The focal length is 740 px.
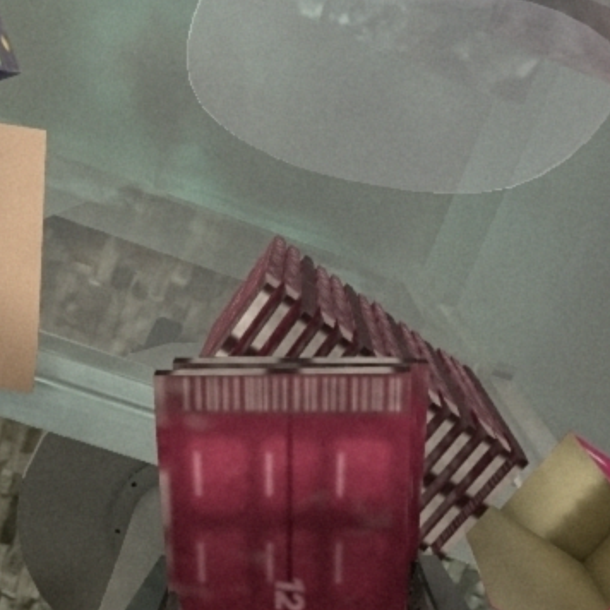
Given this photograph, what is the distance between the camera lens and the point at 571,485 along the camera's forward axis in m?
0.369

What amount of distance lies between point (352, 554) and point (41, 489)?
1.090 meters

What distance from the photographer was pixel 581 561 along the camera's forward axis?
0.380 metres

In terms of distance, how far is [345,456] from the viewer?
0.143m

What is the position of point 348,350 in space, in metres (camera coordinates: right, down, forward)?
(0.015, 0.017, 0.257)

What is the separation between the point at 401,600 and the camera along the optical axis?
0.151 meters

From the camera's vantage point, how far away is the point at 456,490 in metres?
0.264

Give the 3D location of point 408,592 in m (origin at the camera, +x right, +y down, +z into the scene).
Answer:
(0.023, 0.065, 0.163)

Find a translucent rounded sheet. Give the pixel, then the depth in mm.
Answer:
(487, 83), 313 mm

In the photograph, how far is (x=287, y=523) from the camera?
14.6 centimetres

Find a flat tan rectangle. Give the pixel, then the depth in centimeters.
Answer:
(0, 177), 33.1 centimeters

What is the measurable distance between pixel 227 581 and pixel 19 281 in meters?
0.235

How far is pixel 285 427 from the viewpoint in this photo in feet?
0.464

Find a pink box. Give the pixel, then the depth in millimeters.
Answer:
(581, 569), 371 millimeters

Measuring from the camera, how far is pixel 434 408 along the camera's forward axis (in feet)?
0.823
